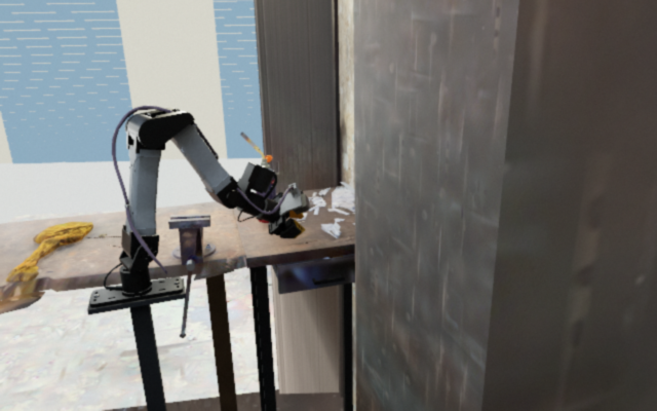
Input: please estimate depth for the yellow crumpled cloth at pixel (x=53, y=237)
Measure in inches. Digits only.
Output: 57.9
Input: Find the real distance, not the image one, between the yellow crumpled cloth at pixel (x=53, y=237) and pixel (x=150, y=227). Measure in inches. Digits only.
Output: 20.4
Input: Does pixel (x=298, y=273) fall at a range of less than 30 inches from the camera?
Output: No
